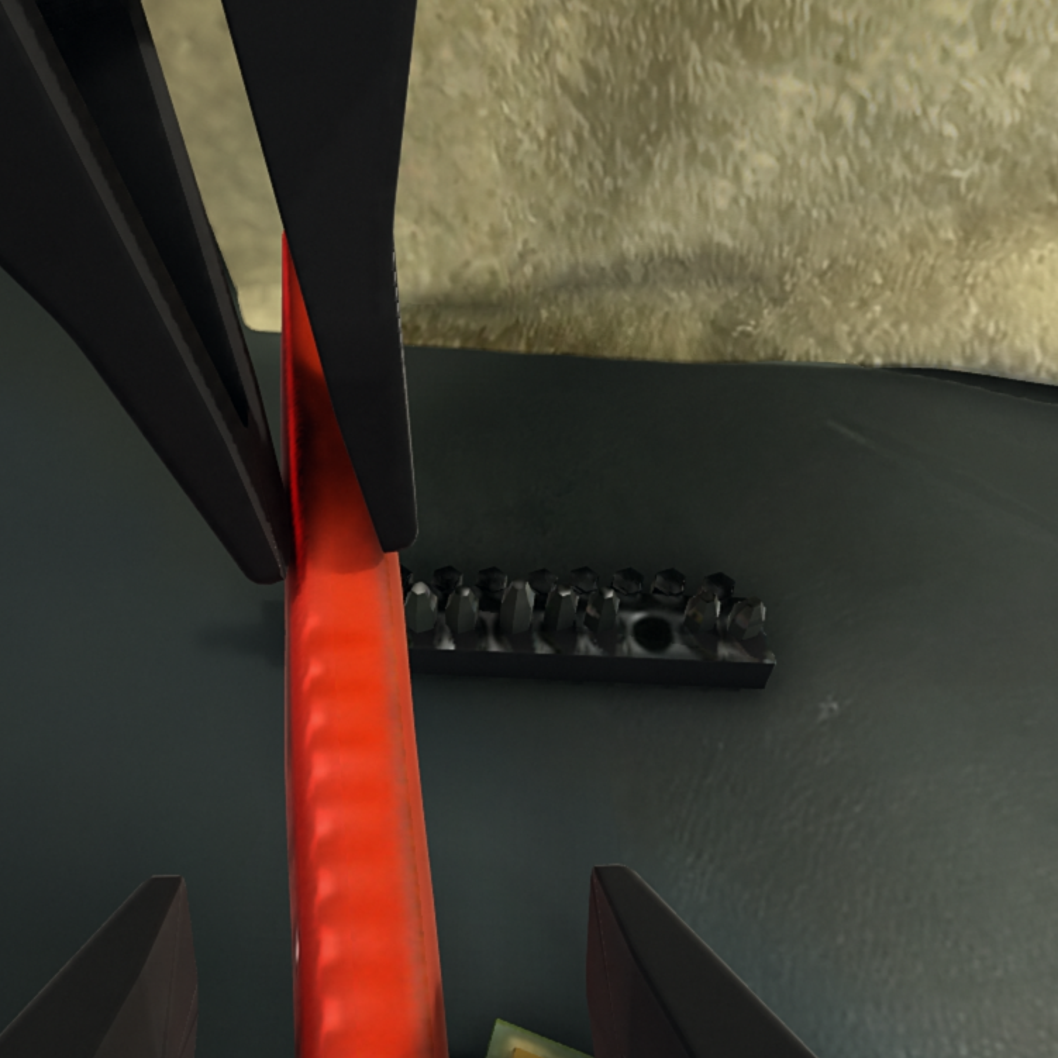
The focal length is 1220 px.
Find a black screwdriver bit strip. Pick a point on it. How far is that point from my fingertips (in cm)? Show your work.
Where the fingertips would meet: at (389, 927), depth ≈ 10.3 cm
Black screwdriver bit strip: at (505, 645), depth ≈ 22.0 cm
Forward = object depth − fingertip depth = 22.0 − 10.3 = 11.7 cm
Right of the fingertips ≈ 2.3 cm
Down from the fingertips ≈ -0.7 cm
Straight-line distance = √(forward² + right² + down²) = √(11.7² + 2.3² + (-0.7)²) = 11.9 cm
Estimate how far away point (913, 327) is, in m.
0.266
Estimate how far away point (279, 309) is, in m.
0.291
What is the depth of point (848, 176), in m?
0.266
